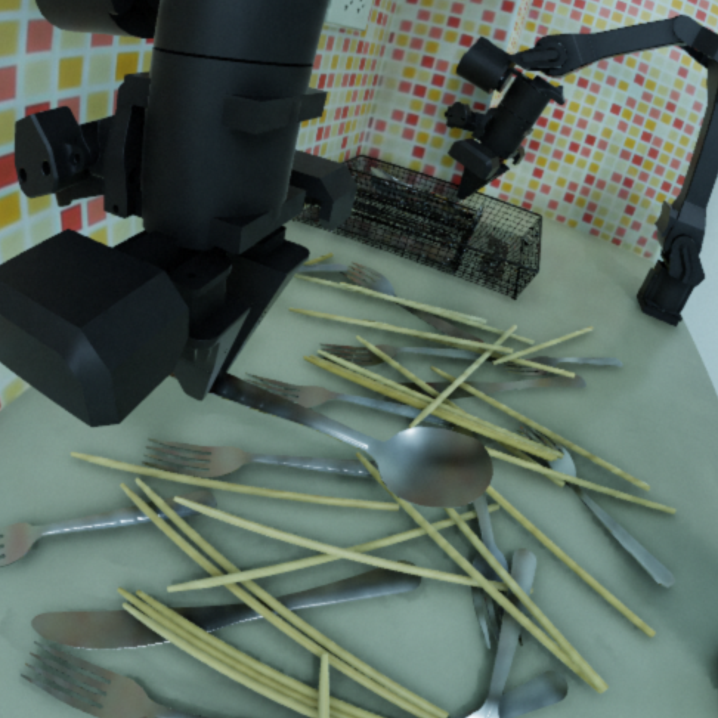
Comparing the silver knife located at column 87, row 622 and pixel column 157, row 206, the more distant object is the silver knife located at column 87, row 622.
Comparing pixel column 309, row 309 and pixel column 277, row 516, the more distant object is pixel column 309, row 309.
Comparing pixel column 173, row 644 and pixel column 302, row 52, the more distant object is pixel column 173, row 644.
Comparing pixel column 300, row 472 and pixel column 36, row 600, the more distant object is pixel column 300, row 472.
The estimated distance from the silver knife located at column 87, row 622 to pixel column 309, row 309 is 0.324 meters.
